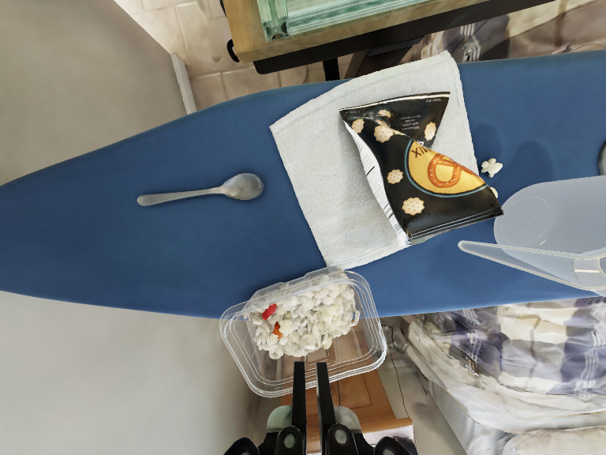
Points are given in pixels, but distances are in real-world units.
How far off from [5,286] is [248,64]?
1.20 meters

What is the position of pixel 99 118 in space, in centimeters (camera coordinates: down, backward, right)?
(-31.7, -50.9, -59.1)

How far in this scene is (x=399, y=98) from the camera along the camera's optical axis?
0.677 ft

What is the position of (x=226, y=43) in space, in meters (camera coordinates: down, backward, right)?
(-0.976, -0.930, -0.408)

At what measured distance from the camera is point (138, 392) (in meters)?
0.51

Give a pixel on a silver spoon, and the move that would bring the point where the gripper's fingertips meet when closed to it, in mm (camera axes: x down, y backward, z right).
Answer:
[241, 189], offset (-152, -119, -89)

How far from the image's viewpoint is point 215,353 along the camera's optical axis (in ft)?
2.86

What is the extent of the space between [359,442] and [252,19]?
475 mm

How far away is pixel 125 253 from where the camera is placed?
25.8 cm

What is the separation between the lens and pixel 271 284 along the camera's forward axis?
27.0 cm

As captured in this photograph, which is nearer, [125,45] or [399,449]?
[399,449]

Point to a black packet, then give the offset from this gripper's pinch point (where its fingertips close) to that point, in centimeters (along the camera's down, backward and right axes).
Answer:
(423, 198), offset (-12.7, -3.9, 10.4)

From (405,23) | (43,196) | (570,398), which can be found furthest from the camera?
(570,398)

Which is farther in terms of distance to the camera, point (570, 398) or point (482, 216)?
point (570, 398)

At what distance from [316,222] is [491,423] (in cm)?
112.1

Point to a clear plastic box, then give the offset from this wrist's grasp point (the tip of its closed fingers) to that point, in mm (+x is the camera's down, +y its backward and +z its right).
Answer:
[346,359], offset (73, -111, 51)

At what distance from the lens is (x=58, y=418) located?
35.4 centimetres

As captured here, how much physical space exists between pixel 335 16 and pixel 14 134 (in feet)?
2.12

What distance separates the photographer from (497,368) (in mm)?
621

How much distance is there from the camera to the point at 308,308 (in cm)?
23.3
